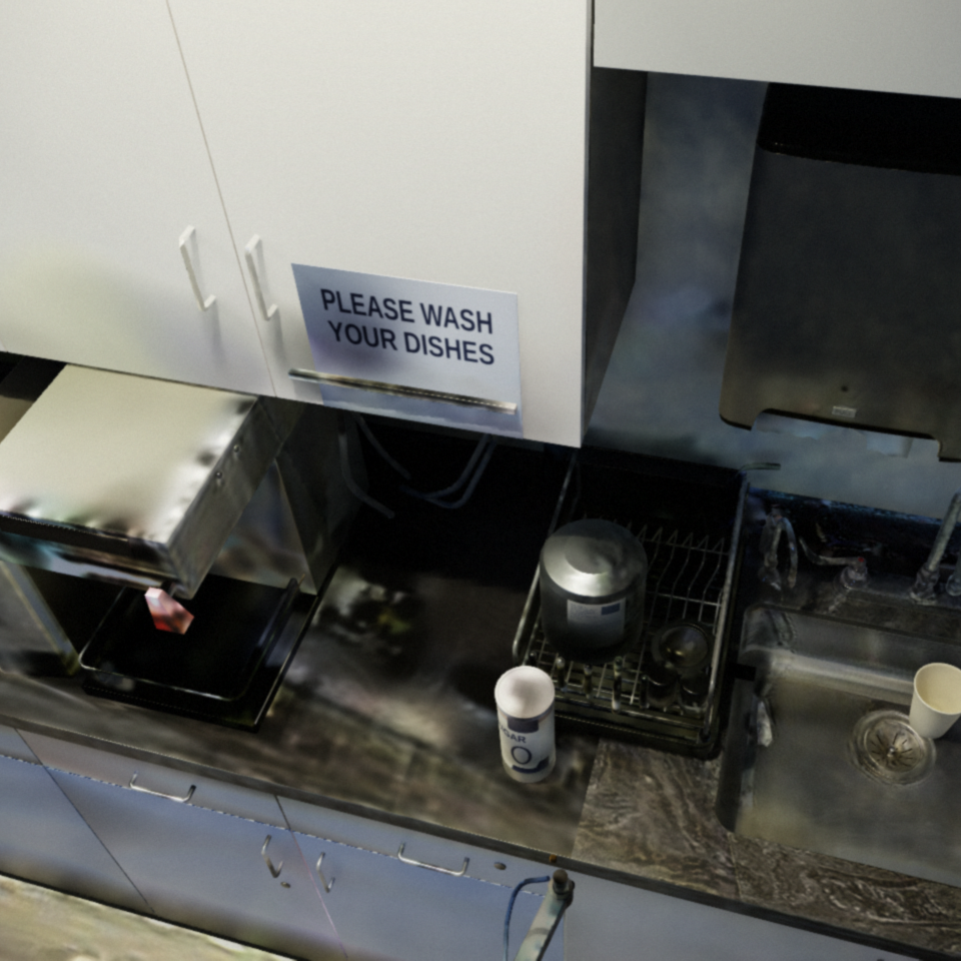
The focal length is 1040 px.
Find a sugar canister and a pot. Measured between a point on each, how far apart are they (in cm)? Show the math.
Sugar canister: at (534, 741), depth ≈ 135.8 cm
Pot: at (607, 579), depth ≈ 139.4 cm
Offset across the image ≈ 23.0 cm
Depth offset = 139.4 - 135.8 = 3.6 cm
Total distance = √(offset across the image² + depth offset²) = √(23.0² + 3.6²) = 23.3 cm
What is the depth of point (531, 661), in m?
1.397
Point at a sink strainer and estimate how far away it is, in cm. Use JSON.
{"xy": [903, 752], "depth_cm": 163.9}
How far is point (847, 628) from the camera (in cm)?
162.6
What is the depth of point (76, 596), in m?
1.563
